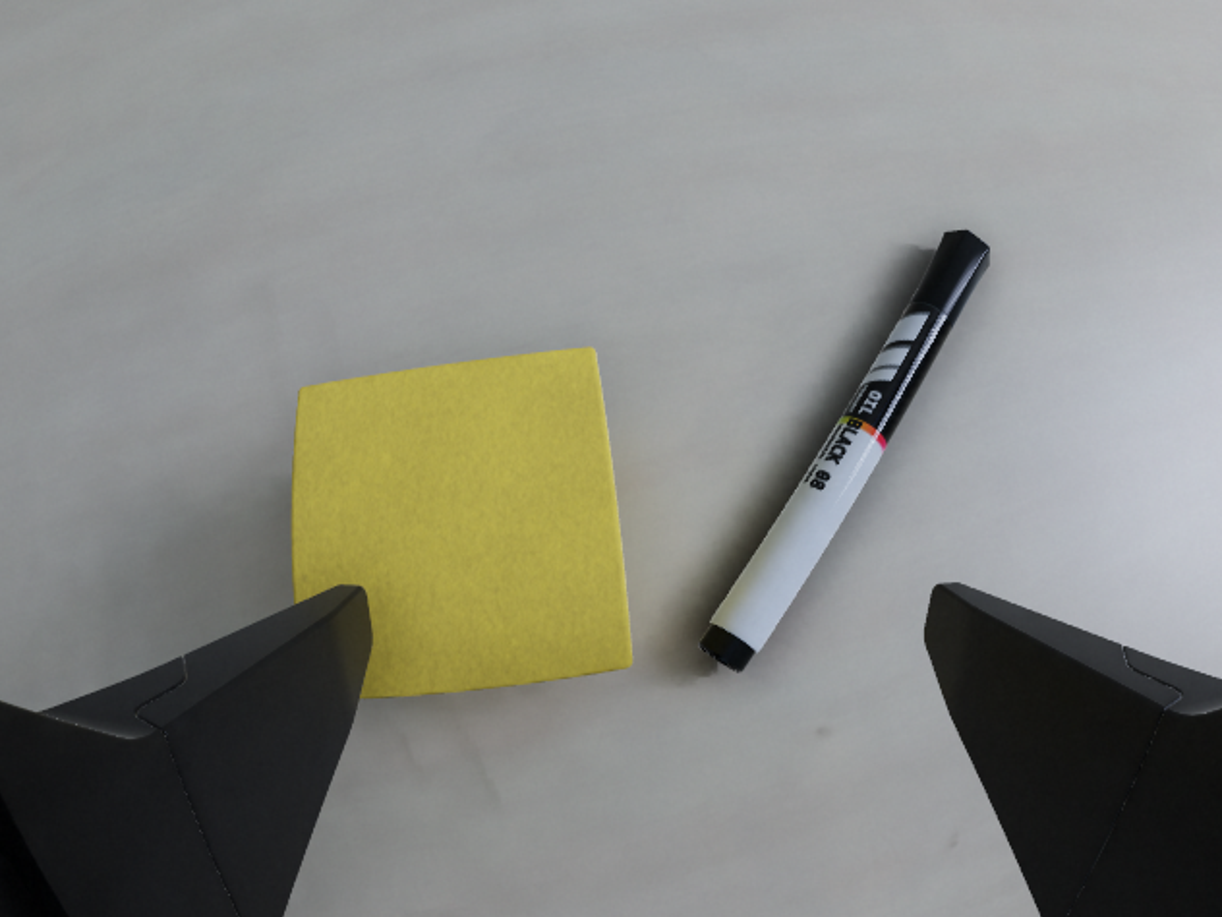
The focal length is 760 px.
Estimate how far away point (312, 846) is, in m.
0.170
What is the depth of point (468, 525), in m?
0.133
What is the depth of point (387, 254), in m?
0.208
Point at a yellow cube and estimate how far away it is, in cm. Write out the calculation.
Position in the image: (476, 447)
Endpoints: (432, 366), (473, 690)
Span in the image = sqrt((473 - 432)^2 + (690 - 366)^2) = 327 px
Real span: about 6.0 cm
Distance = focal length * real span / span in the image = 760 * 6.0 / 327 = 13.9 cm
